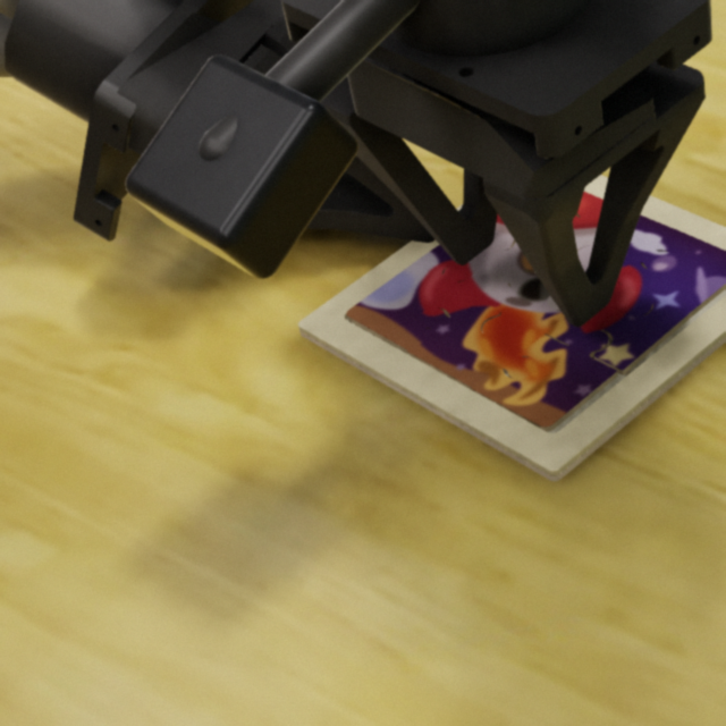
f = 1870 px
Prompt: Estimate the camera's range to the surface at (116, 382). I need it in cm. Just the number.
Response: 58.1

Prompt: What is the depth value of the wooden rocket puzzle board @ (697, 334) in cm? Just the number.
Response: 53.6

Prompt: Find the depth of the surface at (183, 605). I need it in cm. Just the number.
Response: 50.3

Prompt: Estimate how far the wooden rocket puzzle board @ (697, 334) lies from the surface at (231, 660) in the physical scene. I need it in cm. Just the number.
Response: 16.4

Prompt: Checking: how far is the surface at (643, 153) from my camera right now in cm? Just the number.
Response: 51.1

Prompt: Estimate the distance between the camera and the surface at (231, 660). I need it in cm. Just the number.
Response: 48.4

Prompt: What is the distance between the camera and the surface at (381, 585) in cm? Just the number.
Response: 49.3

